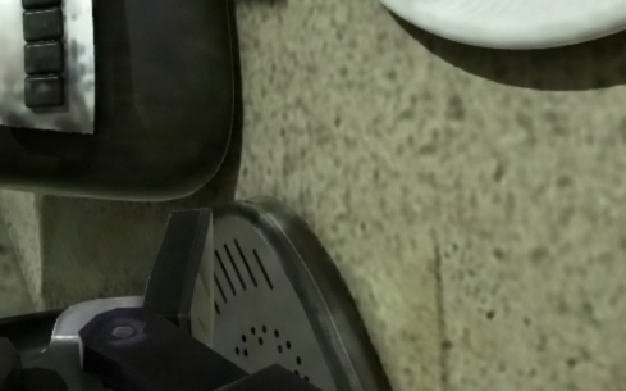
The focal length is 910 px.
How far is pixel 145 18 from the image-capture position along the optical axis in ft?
1.248

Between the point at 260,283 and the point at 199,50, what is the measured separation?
104 millimetres

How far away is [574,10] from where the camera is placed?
25.7 centimetres

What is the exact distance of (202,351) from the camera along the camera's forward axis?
107 millimetres

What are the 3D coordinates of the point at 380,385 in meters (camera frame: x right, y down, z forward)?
(0.026, 0.072, 0.345)

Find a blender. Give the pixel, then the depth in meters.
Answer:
(104, 31), 0.375 meters

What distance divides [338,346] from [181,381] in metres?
0.247

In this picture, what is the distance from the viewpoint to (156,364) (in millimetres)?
105

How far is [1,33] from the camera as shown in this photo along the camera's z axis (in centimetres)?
36.8

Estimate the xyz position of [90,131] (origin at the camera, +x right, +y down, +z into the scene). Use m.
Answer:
(-0.090, -0.026, 0.367)

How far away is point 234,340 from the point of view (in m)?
0.391

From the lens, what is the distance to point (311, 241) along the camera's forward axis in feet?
1.213

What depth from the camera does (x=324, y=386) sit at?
34.8 centimetres
